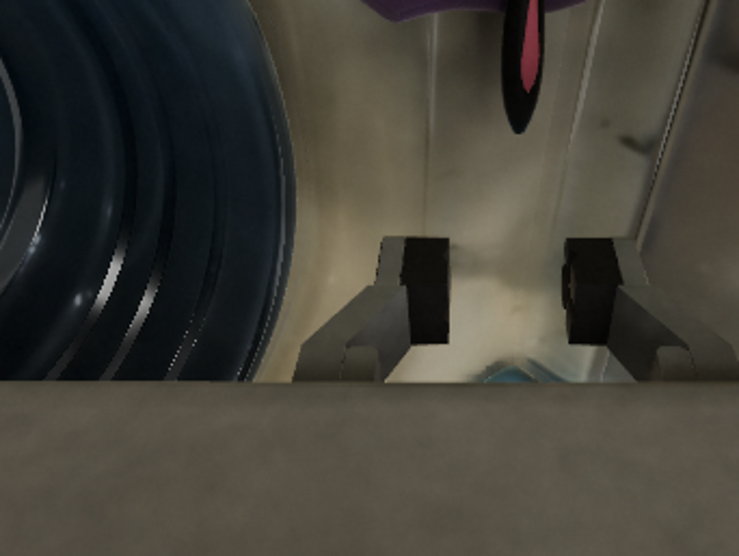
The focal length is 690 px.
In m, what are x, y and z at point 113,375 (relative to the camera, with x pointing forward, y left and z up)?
(0.370, 0.122, -0.045)

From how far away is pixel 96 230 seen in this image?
37.1 cm

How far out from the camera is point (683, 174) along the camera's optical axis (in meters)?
0.253

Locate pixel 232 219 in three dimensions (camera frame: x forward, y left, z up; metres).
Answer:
(0.320, 0.059, 0.027)

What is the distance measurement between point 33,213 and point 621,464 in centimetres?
36.3

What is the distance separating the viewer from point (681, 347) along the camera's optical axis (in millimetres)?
119

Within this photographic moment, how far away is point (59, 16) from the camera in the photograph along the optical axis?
0.297 meters

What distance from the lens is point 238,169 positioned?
0.987ft

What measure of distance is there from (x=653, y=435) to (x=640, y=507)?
0.036 ft

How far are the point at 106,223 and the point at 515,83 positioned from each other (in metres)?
0.240

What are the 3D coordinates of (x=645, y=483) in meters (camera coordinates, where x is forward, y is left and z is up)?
(0.092, -0.037, -0.027)

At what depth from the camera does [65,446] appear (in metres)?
0.108

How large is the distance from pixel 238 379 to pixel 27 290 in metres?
0.136

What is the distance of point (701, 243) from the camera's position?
0.858 feet

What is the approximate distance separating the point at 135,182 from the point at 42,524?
27.0 cm

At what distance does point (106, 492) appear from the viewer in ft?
0.334

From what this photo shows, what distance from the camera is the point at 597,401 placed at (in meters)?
0.102

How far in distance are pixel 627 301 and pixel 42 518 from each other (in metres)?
0.099
